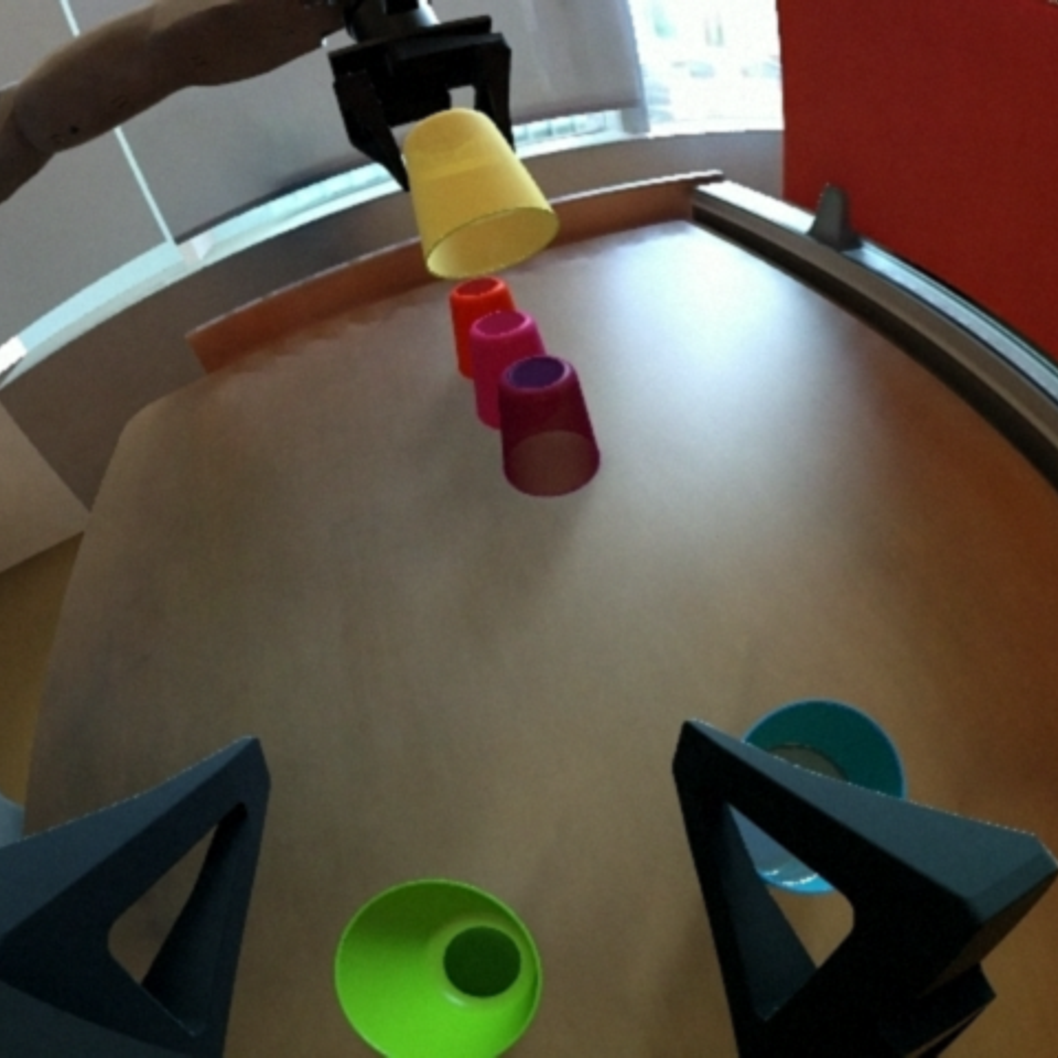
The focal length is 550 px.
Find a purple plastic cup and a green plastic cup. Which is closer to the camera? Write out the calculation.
Purple plastic cup: pixel (554, 408), depth: about 34.9 cm
Green plastic cup: pixel (393, 984), depth: about 17.9 cm
Compare the depths: 17.9 < 34.9
Answer: green plastic cup
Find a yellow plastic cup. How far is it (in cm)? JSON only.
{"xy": [483, 223], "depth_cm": 29.8}
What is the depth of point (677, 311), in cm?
53.1
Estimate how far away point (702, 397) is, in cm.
43.2
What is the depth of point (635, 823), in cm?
24.0
